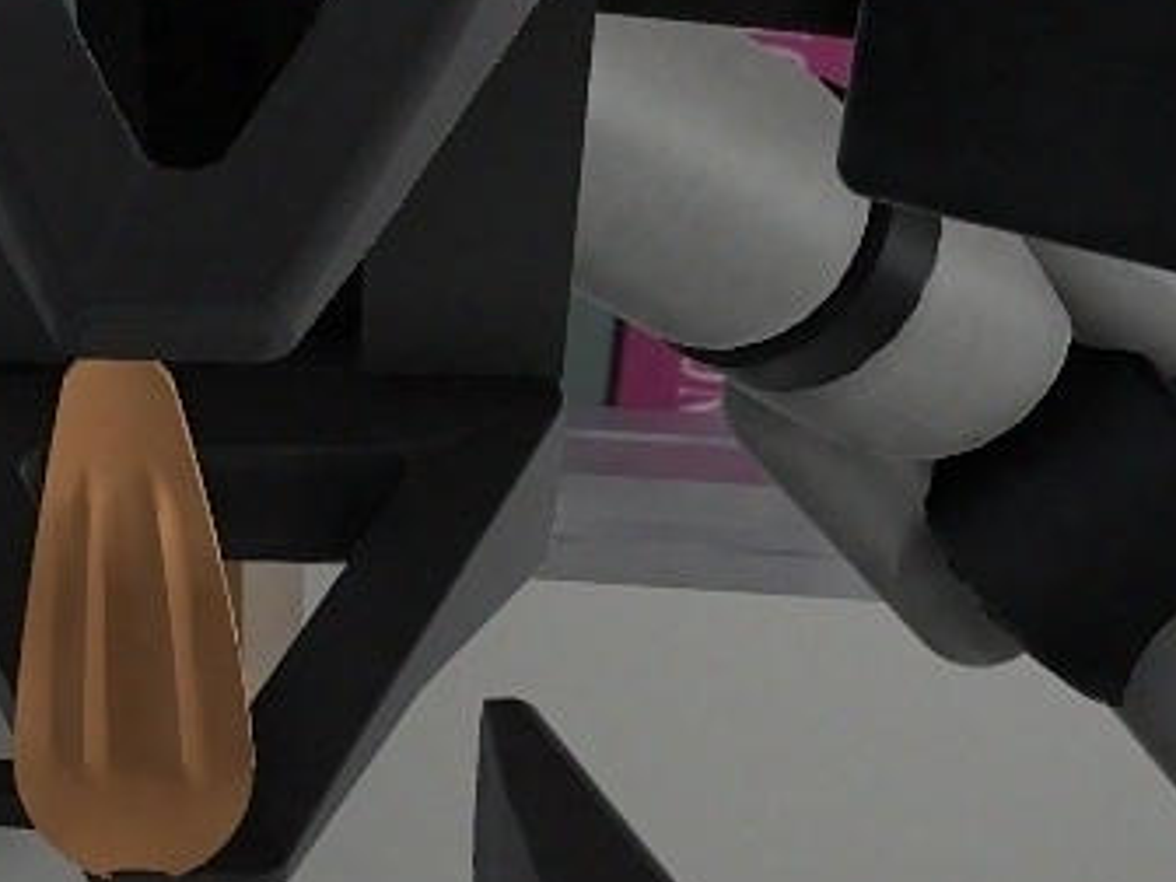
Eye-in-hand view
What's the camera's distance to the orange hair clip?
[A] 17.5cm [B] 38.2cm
[A]
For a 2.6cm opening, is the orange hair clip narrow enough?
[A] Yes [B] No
[A]
